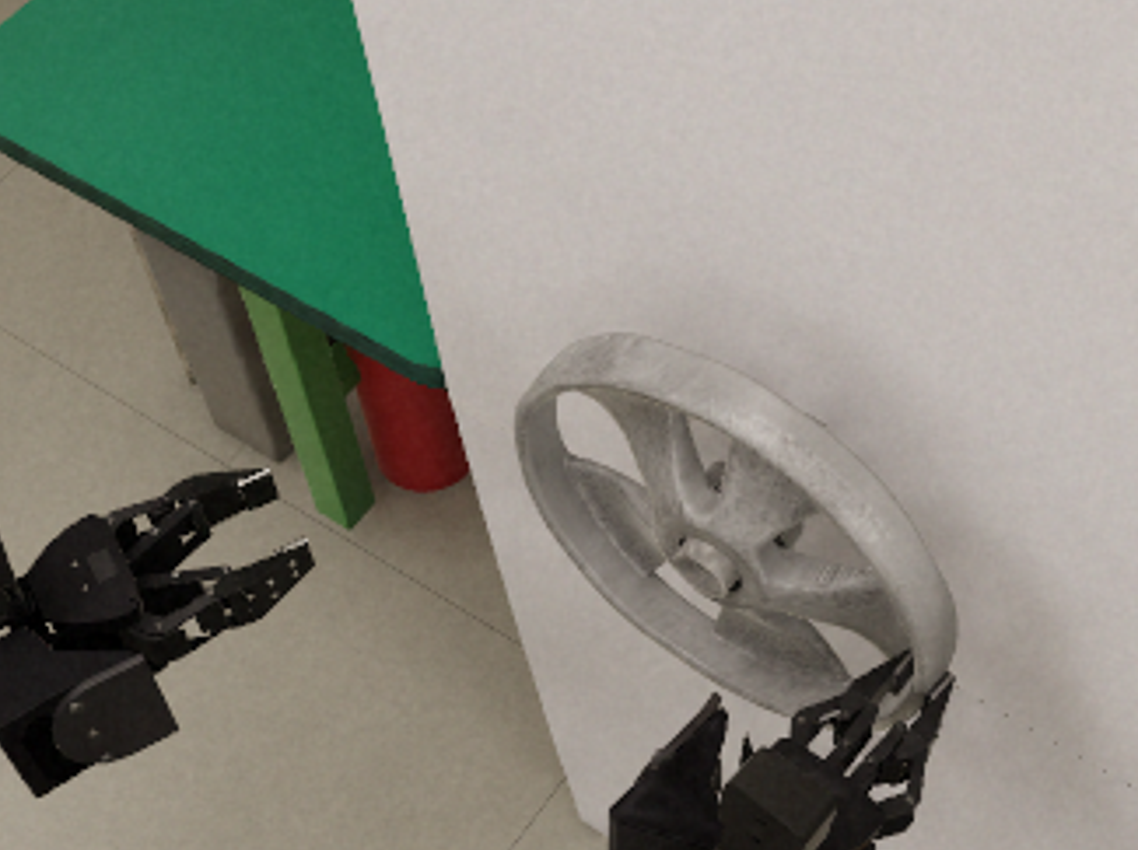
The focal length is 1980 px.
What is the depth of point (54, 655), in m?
1.084
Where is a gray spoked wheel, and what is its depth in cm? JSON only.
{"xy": [576, 505], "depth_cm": 125.2}
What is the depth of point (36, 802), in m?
2.182
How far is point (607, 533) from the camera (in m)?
1.267
